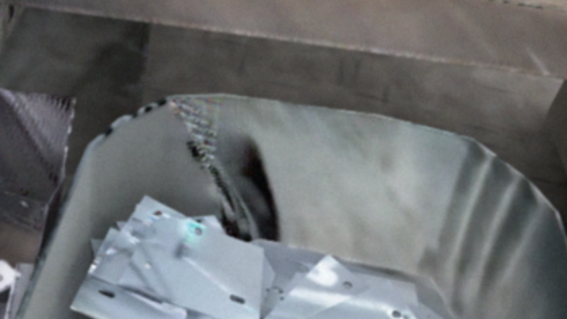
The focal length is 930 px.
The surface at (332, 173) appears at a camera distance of 0.50 m.
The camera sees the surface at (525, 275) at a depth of 0.45 m.
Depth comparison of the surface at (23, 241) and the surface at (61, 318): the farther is the surface at (23, 241).
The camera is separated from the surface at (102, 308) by 0.40 m.
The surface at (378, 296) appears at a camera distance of 0.44 m.
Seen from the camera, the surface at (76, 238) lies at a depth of 0.42 m.
